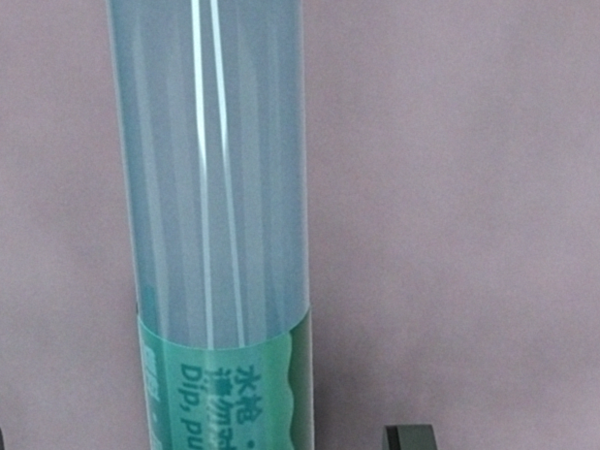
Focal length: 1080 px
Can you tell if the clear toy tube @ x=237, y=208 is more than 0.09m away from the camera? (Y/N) Y.
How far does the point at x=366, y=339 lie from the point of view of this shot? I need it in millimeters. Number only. 192
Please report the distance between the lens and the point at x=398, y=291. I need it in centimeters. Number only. 18.6
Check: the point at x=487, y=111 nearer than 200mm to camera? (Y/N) Y.
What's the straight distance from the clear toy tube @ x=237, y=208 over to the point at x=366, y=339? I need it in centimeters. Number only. 5.4
